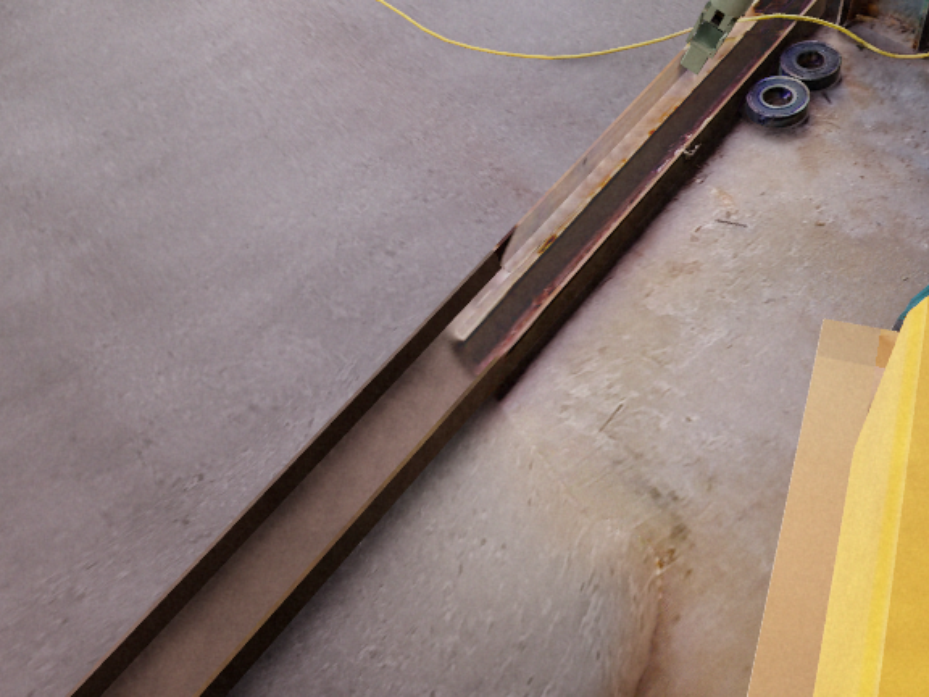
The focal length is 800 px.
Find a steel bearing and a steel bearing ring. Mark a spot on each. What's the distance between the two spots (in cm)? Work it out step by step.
Steel bearing: pixel (791, 58), depth ≈ 133.7 cm
Steel bearing ring: pixel (762, 91), depth ≈ 130.8 cm
Difference in the image plane ≈ 8.5 cm
Depth difference = 133.7 - 130.8 = 2.9 cm
Distance = √(difference in the image plane² + depth difference²) = √(8.5² + 2.9²) = 9.0 cm
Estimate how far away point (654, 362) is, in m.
1.092
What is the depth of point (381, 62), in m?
1.562
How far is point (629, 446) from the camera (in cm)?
103.0
